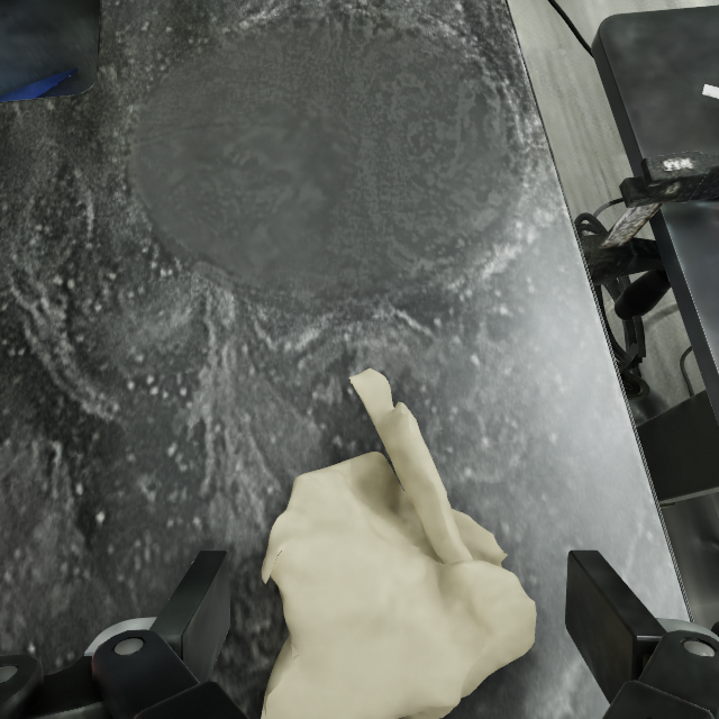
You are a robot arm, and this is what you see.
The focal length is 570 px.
[request] Say which is nearer to the lens: the surface at (56, 327) or the crumpled paper at pixel (354, 646).
(1) the surface at (56, 327)
(2) the crumpled paper at pixel (354, 646)
[reply] 2
[request] Compute the depth of the surface at (389, 112) in camera coordinates.
(1) 231 mm
(2) 351 mm
[reply] 1
[request] The surface at (109, 99): how much farther than the surface at (434, 331)?
(1) 10 mm
(2) 37 mm
(3) 72 mm
(4) 19 mm
[reply] 2
[request] In terms of depth, which comes first from the camera: the surface at (71, 369) or the surface at (603, 21)?
(1) the surface at (71, 369)
(2) the surface at (603, 21)
[reply] 1
[request] What is the Euclidean distance between the crumpled paper at pixel (354, 646) and the surface at (71, 369)?
(1) 130 mm
(2) 74 mm
[reply] 1
[request] Tell me how far it is between the surface at (56, 327) and the surface at (434, 331).
(1) 189 mm
(2) 130 mm
[reply] 2
[request] Estimate how far the surface at (603, 21) lies from the surface at (37, 642) in the physical scene.
(1) 494 mm
(2) 1069 mm
(3) 229 mm
[reply] 1
[request] Camera distance of the surface at (37, 642)?
(1) 163 mm
(2) 51 mm
(3) 92 mm
(4) 290 mm
[reply] 1
